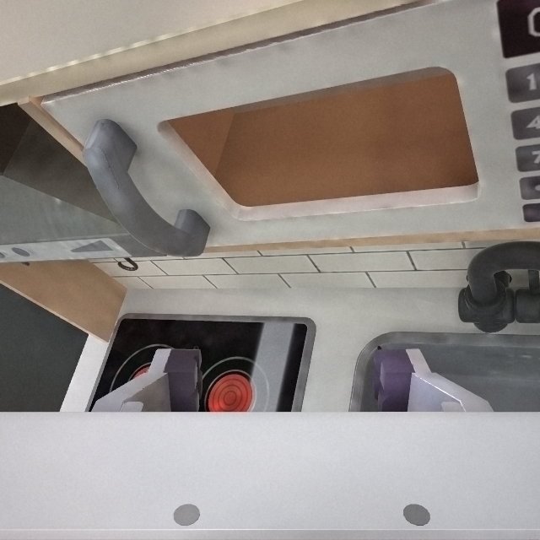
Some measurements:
Q: For alignment with the faucet seen at 483,283, is a left correction of the hand required? Return a boolean.
A: False
Q: Do you know how far the fingertips are from the surface at 286,386?
A: That's about 0.379 meters.
Q: is the surface at 94,137 on the gripper's right side
Return a boolean.
A: False
Q: Tell me how far into the scene the faucet seen at 483,283 sits, measured from the camera.
A: It's roughly 0.434 meters from the lens.
Q: How distant is the surface at 67,127 from the gripper fingertips?
A: I'd put it at 0.151 meters.
Q: Tell me how much farther the gripper must advance to line up with the surface at 94,137.
A: Roughly 0.072 meters.
